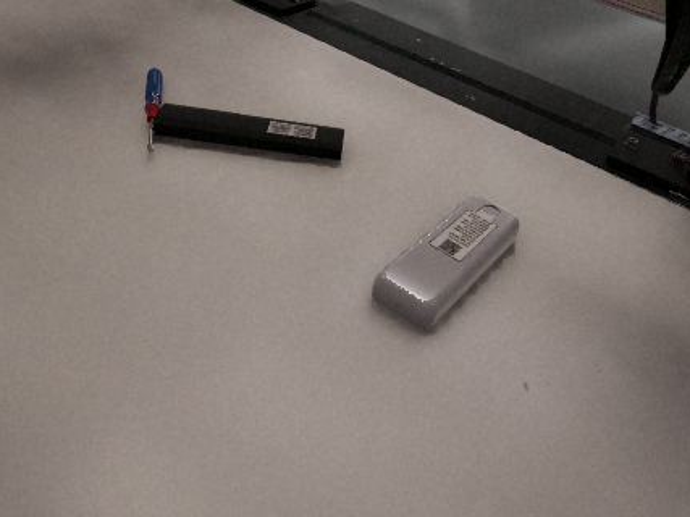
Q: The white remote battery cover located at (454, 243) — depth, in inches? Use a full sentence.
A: By my estimate, the white remote battery cover located at (454, 243) is 15.2 inches from the camera.
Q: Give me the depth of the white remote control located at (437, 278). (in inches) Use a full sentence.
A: The z-distance from the camera to the white remote control located at (437, 278) is 14.1 inches.
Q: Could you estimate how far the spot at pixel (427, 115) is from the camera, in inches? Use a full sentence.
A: The camera sees the spot at pixel (427, 115) at a depth of 22.0 inches.
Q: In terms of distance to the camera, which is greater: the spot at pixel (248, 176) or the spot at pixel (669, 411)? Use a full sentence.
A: Checking the spot at pixel (248, 176) against the spot at pixel (669, 411), the farther from the camera turns out to be the spot at pixel (248, 176).
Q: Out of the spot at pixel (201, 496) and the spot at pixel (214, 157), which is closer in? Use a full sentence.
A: Between the spot at pixel (201, 496) and the spot at pixel (214, 157), the one that comes first in depth is the spot at pixel (201, 496).
